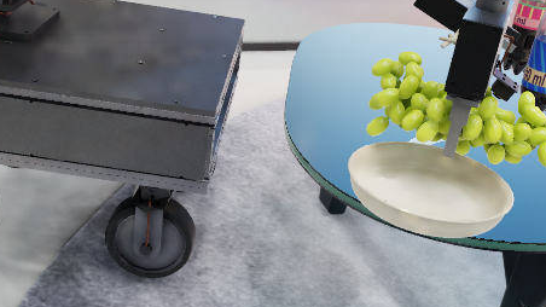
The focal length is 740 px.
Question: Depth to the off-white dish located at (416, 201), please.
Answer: ~0.89 m

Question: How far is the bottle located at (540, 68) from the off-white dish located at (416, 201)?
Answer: ~0.45 m

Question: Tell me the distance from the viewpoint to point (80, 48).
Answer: ~1.23 m

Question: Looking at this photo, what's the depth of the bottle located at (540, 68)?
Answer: ~1.20 m

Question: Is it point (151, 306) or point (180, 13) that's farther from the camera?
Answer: Point (180, 13)

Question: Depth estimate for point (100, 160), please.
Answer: ~1.11 m

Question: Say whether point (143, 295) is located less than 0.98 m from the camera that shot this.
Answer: No

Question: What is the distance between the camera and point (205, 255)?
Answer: ~1.40 m

